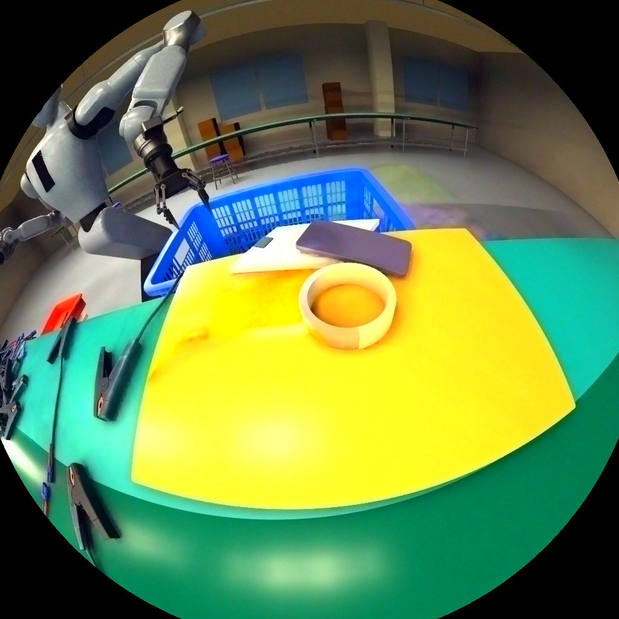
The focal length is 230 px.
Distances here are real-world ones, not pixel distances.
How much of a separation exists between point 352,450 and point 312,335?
10.7 cm

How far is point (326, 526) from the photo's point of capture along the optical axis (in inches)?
4.94

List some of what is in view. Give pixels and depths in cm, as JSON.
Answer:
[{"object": "cable clamp", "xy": [64, 338], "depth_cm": 28.2}, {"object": "blue plastic crate", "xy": [394, 213], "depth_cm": 46.9}, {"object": "board", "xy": [456, 343], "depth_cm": 18.8}]

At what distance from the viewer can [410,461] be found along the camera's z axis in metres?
0.133

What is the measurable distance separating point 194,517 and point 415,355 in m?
0.257

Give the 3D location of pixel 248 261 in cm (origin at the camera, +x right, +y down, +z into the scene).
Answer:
(-8.0, -6.3, 29.2)

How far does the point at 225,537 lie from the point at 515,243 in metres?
0.600

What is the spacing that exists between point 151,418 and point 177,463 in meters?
0.057

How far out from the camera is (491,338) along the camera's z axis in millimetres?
182

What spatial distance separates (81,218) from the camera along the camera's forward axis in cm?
46.9

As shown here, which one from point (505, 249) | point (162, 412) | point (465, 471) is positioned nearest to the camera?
point (465, 471)

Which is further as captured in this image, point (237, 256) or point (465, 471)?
point (237, 256)

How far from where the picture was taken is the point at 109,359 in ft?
0.841

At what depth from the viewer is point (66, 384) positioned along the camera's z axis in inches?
9.22

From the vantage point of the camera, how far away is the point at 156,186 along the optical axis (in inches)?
13.64

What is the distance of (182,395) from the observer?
0.191m

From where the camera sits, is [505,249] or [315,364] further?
[505,249]

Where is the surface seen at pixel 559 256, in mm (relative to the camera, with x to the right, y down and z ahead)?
(529, -113, 271)
